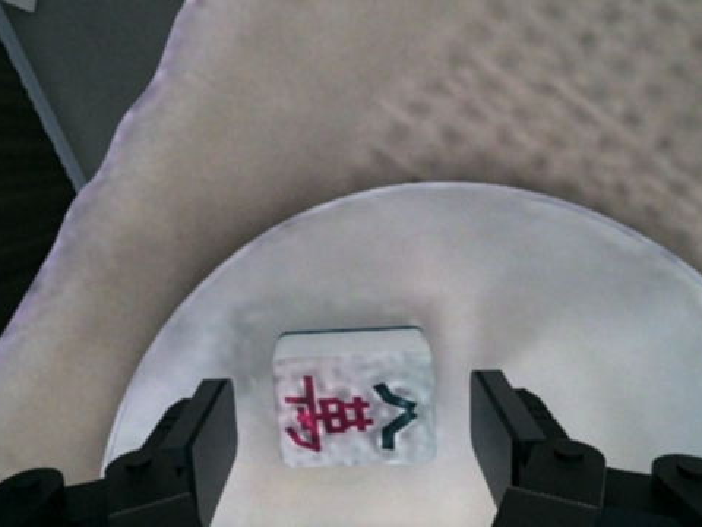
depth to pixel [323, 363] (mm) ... 147
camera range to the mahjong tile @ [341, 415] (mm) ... 151
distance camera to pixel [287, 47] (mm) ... 155
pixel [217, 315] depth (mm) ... 159
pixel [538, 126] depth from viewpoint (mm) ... 160
